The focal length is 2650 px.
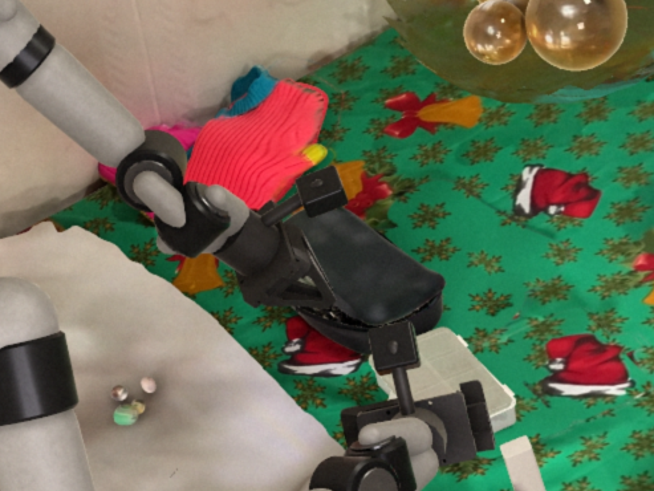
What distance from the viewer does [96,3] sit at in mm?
2900

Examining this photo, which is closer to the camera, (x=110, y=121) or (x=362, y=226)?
(x=110, y=121)

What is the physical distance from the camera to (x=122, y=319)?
279.4 cm

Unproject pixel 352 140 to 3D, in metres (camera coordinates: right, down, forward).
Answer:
(0.028, -0.119, 2.990)

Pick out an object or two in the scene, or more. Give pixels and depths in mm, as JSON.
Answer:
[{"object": "small gold bauble", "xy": [507, 28], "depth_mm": 2998}, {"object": "large gold bauble", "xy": [568, 23], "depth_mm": 2946}]

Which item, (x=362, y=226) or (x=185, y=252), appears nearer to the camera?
(x=185, y=252)

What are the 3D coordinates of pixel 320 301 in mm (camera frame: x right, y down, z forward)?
(-6, 55, 2602)

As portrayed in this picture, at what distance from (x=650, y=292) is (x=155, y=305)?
51.8 cm

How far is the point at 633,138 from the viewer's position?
2920 millimetres

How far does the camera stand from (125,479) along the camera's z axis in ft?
8.509

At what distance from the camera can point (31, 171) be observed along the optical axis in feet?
9.697

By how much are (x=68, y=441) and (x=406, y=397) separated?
0.446 meters

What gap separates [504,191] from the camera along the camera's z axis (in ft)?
9.451

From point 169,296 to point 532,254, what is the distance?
38.6 cm

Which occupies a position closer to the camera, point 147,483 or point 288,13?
point 147,483

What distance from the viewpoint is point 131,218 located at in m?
2.936

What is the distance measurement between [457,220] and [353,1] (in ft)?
1.291

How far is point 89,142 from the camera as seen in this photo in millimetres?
2457
